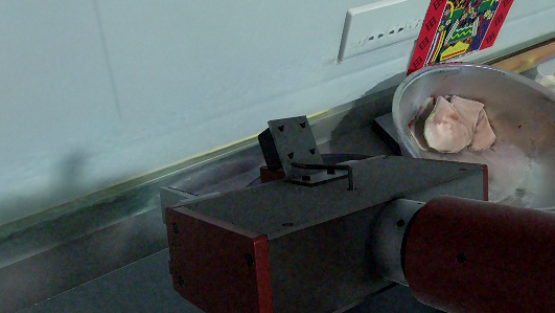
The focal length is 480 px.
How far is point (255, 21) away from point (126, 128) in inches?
8.46

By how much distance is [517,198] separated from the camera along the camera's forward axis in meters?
0.76

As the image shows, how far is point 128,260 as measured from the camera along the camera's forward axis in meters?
0.67

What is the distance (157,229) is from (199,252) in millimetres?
524

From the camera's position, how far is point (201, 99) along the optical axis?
0.66 meters

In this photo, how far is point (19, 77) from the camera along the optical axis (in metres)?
0.50

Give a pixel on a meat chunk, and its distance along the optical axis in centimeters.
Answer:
(472, 107), 83.1 centimeters

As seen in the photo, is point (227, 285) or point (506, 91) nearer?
point (227, 285)

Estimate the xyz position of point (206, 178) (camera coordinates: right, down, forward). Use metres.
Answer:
(-0.112, 0.034, 0.758)

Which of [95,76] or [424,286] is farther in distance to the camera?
[95,76]

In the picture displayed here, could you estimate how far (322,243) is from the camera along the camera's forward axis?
193mm

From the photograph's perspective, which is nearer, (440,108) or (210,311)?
(210,311)

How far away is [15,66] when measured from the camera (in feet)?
1.60

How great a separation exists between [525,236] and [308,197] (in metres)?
0.09

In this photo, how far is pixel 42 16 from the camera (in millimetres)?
467

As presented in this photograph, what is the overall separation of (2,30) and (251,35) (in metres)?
0.29

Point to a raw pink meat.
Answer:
(487,138)

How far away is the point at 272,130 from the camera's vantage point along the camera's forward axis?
263 mm

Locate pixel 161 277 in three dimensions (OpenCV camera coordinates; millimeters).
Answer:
(-155, 162, 649)
